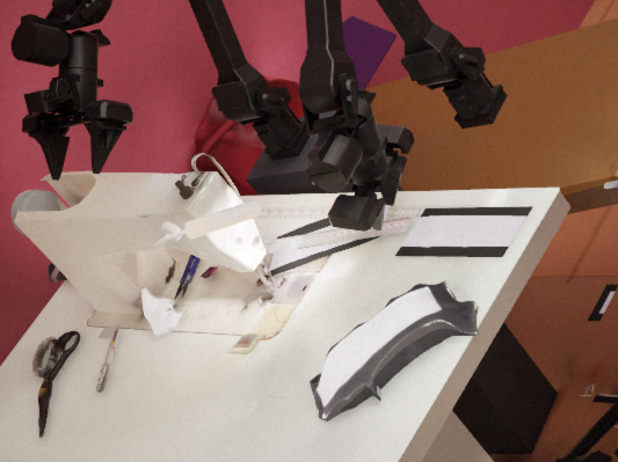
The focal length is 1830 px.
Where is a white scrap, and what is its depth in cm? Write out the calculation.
Position in the image: (161, 313)
Endpoints: (144, 316), (172, 300)
Apparent size = √((172 − 144)² + (316 − 300)²) = 32 px
Actual size ≈ 5.0 cm
Depth = focal length × actual size / apparent size = 1830 × 5.0 / 32 = 285.9 cm
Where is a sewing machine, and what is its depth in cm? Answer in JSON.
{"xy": [116, 243], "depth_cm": 274.4}
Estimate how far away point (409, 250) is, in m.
2.595
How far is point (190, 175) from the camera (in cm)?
264.2
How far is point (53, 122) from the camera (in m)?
2.696
